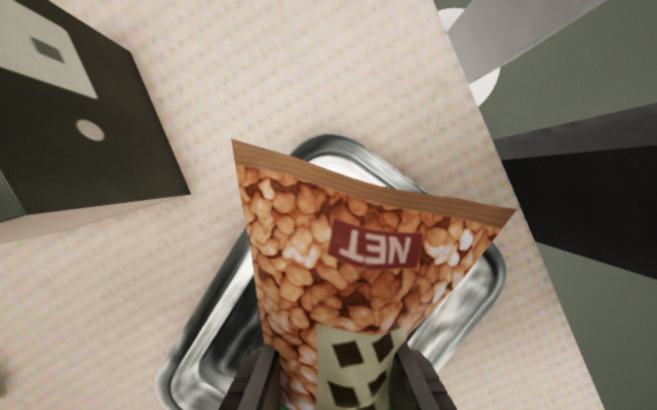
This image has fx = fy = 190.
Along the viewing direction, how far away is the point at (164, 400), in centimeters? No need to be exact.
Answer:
roughly 15 cm
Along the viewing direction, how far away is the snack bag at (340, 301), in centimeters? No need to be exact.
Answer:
roughly 5 cm
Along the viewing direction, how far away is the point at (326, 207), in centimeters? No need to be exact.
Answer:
roughly 6 cm
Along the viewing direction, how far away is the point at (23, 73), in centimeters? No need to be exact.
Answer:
roughly 8 cm
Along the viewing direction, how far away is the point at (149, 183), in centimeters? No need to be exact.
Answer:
roughly 12 cm
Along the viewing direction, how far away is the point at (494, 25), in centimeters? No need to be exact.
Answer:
roughly 27 cm
